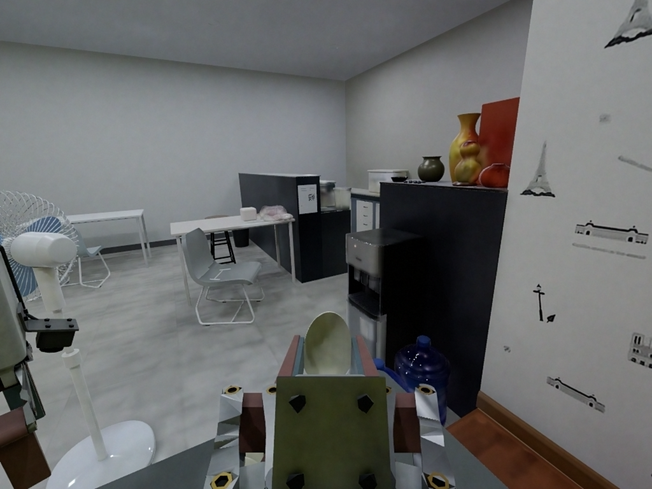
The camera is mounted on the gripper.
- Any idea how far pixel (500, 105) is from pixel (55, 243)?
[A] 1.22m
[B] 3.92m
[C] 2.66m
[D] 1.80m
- D
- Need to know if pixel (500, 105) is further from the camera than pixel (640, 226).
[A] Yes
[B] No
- A
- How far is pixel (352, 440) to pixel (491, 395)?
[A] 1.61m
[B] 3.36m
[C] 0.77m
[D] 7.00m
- A
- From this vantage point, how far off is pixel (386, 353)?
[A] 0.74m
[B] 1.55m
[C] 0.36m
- B
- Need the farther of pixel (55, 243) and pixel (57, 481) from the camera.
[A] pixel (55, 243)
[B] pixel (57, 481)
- B
